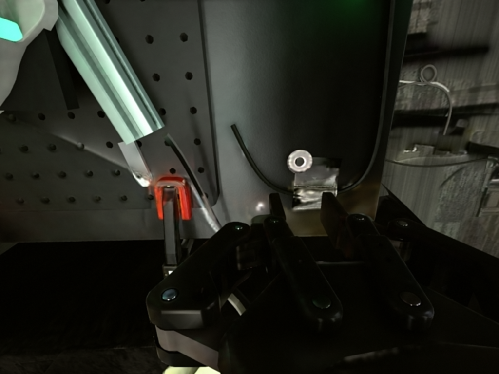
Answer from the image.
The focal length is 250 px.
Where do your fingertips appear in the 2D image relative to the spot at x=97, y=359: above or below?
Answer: Above.
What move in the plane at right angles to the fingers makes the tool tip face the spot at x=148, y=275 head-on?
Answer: Left by 19.4 centimetres, down by 19.4 centimetres.
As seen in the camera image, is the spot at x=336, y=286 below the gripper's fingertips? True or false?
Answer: True.
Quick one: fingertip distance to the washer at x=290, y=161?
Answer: About 6.3 centimetres.
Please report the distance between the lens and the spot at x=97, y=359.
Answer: About 28.9 centimetres.
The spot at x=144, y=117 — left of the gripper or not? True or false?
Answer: True.
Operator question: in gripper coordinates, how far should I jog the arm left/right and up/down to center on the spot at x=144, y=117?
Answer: Left by 11.0 centimetres, up by 5.6 centimetres.
